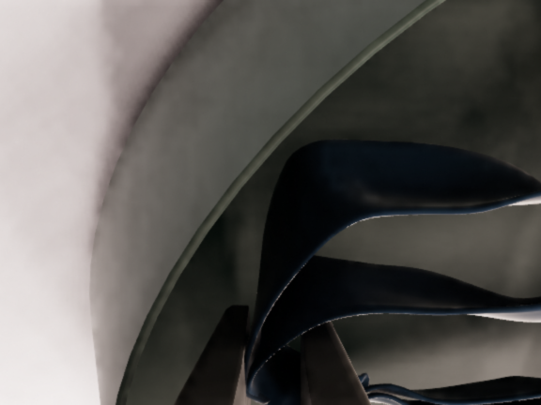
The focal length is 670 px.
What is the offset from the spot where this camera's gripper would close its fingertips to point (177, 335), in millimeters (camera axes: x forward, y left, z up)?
(8, 17, -2)

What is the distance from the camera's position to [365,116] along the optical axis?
0.102m

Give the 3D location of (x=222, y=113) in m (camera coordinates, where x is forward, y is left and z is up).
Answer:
(0.073, 0.005, 0.010)

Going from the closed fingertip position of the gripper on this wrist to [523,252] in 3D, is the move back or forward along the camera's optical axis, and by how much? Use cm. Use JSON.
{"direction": "forward", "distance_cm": 2.5}

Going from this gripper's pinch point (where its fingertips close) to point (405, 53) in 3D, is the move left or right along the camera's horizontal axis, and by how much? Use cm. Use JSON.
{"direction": "right", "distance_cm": 1.9}

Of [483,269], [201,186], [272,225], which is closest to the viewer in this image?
[201,186]

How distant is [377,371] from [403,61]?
7.1cm

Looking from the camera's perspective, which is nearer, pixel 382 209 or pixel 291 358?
pixel 382 209

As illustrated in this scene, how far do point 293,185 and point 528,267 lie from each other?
7.1cm

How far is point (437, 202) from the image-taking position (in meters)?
0.089

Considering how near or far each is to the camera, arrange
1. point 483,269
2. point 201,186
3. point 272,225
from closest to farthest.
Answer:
1. point 201,186
2. point 272,225
3. point 483,269

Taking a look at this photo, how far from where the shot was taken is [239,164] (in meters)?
0.066

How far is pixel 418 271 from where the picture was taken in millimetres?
104

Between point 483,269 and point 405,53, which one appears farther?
point 483,269

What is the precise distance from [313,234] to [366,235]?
0.037m

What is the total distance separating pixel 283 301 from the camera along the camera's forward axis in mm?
98

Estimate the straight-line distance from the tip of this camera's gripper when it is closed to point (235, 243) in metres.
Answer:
0.015

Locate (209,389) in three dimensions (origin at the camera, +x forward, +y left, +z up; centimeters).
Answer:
(8.1, 0.7, -2.2)

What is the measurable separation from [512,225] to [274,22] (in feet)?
0.242

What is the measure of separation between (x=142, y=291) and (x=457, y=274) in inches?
2.97

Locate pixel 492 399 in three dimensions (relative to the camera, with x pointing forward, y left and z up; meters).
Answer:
(0.123, -0.041, -0.036)

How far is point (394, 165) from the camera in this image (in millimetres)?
93

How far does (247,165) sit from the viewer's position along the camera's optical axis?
65 mm

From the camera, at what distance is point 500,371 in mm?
156

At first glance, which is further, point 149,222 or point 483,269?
point 483,269

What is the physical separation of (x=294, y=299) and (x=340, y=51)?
0.044 m

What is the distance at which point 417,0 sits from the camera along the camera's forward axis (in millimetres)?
61
